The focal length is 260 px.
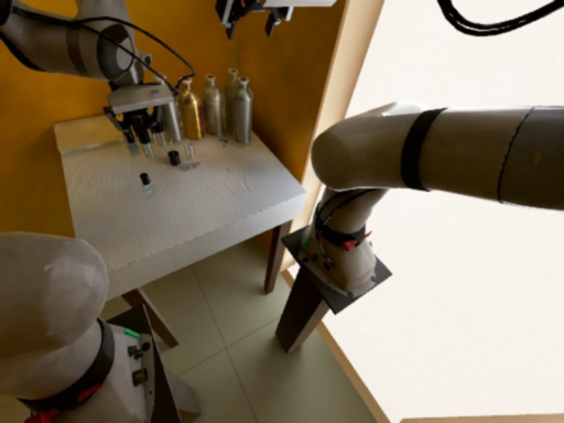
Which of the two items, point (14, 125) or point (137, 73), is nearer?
point (137, 73)

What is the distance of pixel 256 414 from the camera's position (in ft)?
3.63

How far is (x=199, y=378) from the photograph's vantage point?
116.2 centimetres

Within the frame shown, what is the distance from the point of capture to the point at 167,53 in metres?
0.90

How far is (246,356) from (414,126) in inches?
49.51

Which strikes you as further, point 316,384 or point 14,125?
point 316,384

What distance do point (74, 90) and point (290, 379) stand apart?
141.4 centimetres

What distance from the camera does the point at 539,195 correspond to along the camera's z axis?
10.13 inches

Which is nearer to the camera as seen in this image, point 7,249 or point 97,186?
point 7,249

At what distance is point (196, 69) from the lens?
0.99 meters

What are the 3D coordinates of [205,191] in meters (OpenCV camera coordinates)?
(-0.230, -0.061, 0.778)

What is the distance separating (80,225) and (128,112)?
1.017 feet

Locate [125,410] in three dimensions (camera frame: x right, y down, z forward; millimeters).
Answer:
(-234, 297, 387)

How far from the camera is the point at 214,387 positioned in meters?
1.15

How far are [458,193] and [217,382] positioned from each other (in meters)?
1.25

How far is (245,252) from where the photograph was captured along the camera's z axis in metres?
1.59

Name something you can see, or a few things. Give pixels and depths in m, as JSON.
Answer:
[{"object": "gold bottle", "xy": [192, 106], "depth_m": 0.823}, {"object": "metallic bottle", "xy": [213, 101], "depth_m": 0.846}, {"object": "rectangular block", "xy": [97, 133], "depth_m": 0.863}]

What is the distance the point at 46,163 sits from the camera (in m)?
0.94
